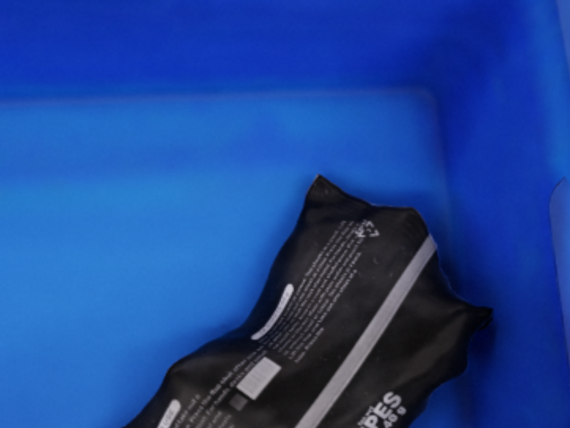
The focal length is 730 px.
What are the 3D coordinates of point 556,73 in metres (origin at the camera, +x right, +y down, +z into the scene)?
(0.083, -0.043, 0.221)

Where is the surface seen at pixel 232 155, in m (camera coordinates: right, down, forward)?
(-0.019, -0.022, 0.278)

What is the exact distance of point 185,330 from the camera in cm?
26.3

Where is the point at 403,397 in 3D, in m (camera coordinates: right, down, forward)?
(0.039, 0.061, 0.238)

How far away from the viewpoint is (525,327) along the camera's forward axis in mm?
234

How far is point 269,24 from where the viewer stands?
24.6 cm

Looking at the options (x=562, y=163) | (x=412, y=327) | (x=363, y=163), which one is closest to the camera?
(x=562, y=163)

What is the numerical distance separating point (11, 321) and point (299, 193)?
4.39 inches

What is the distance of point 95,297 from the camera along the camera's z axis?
0.860 feet

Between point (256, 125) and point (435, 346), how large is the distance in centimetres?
10.7

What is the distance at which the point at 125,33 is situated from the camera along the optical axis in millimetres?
245

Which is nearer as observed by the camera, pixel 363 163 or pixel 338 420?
pixel 338 420

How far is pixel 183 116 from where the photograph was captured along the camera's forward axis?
0.28 m

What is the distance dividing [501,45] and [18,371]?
19.9 cm

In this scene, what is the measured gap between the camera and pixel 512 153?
24.2 centimetres

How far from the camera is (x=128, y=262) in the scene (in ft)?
0.87

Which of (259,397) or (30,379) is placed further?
(30,379)

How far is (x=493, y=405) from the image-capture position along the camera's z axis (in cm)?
25.3

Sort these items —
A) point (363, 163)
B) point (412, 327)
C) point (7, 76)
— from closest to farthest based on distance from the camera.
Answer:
1. point (412, 327)
2. point (7, 76)
3. point (363, 163)

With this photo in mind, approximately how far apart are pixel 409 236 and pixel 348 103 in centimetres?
6.3

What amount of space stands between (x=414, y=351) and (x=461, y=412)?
47mm

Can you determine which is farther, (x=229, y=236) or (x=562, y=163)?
(x=229, y=236)

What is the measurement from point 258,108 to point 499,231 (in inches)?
4.01
